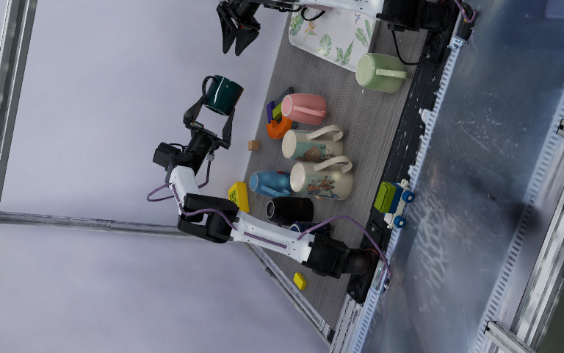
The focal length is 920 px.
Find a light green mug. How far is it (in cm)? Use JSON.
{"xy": [381, 79], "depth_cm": 217.3}
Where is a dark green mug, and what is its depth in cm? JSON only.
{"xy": [223, 89], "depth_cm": 244.5}
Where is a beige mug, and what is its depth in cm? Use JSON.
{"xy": [339, 187], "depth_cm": 233.6}
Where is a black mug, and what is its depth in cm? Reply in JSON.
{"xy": [288, 211], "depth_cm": 247.5}
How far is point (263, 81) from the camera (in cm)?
284.6
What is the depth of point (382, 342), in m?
2.17
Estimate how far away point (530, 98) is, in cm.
180.9
